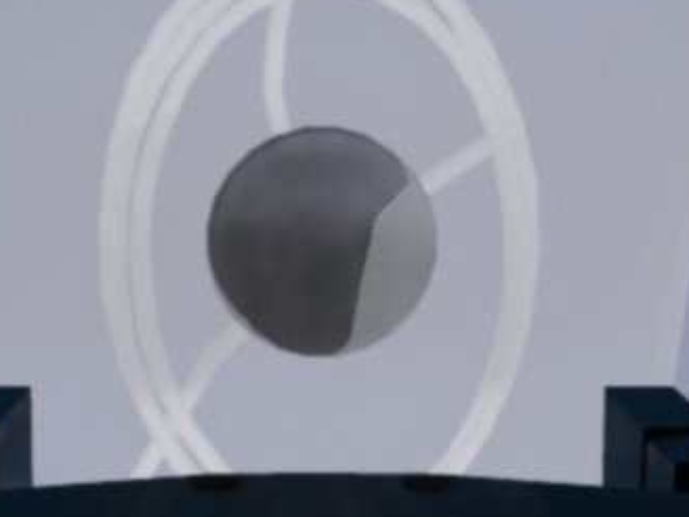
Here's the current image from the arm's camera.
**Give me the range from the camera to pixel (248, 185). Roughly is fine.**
Pixel (248, 185) sits about 22 cm away.

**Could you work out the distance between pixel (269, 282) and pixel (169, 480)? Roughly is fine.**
About 8 cm.

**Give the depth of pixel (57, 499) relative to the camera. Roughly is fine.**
It's 13 cm away.

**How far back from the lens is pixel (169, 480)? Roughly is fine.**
It's about 14 cm away.

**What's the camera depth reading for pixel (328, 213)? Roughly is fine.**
Depth: 22 cm.

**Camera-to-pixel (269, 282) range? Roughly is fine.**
The camera is 22 cm from pixel (269, 282).

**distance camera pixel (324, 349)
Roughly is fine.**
About 22 cm from the camera.

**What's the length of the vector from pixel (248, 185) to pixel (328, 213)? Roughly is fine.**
That's roughly 1 cm.

